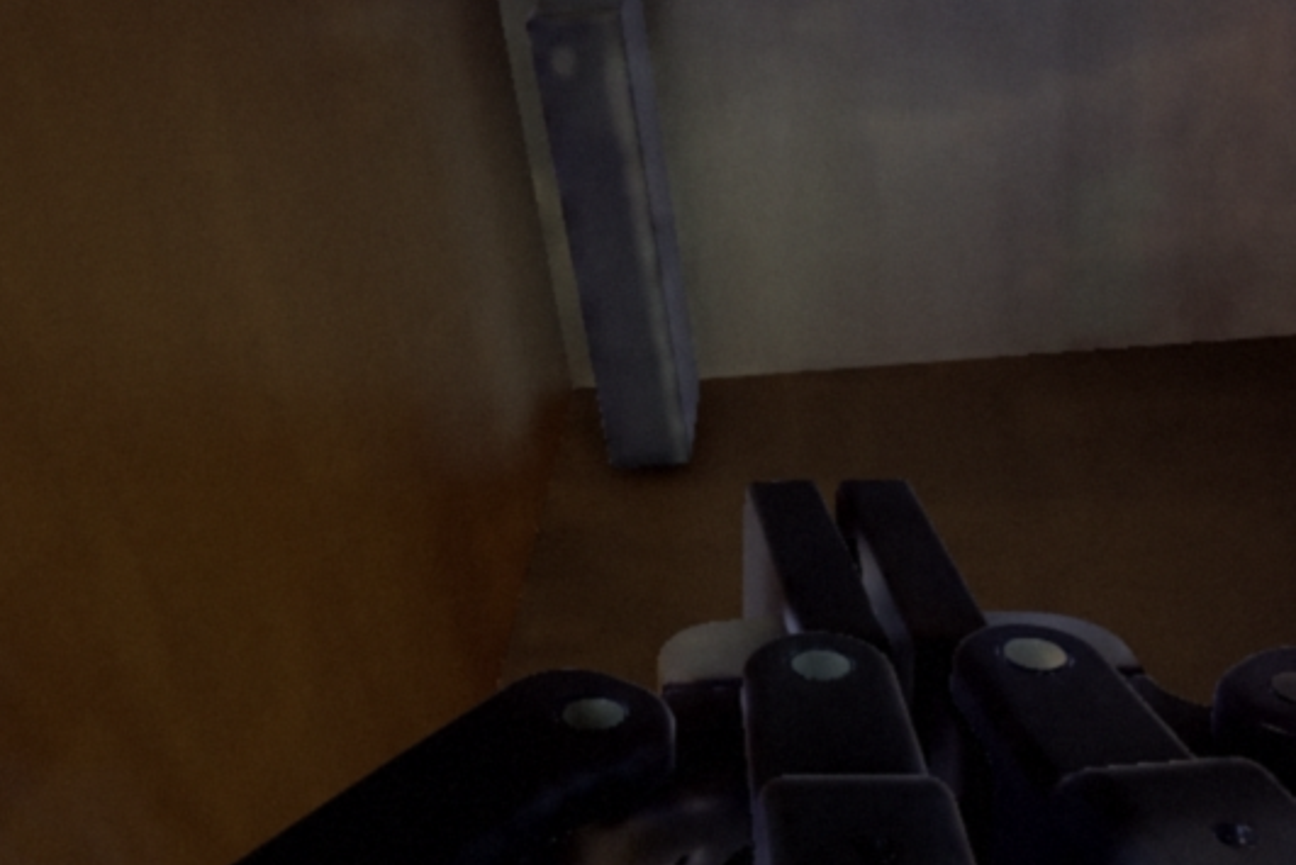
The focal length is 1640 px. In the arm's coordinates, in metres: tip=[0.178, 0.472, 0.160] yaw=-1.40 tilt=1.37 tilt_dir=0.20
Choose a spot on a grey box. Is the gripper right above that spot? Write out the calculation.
Grey box: pixel (637, 244)
Spot straight below the gripper: below the image
Offset right in the image ~ -0.014 m
Offset up in the image ~ 0.228 m
Image right, in the arm's axes = (cos(yaw), sin(yaw)) = (cos(-1.40), sin(-1.40)) = (0.170, -0.985)
Image up, in the arm's axes = (-sin(yaw), cos(yaw)) = (0.985, 0.170)
Move = offset right * image right + offset up * image up = -0.014 * (0.170, -0.985) + 0.228 * (0.985, 0.170) = (0.222, 0.053) m
New position = tip + move = (0.178, 0.472) + (0.222, 0.053) = (0.400, 0.525) m
Distance to move = sqrt(0.222**2 + 0.053**2) = 0.228 m
Lined up (within 0.02 m)? 0.228 >= 0.02, so no
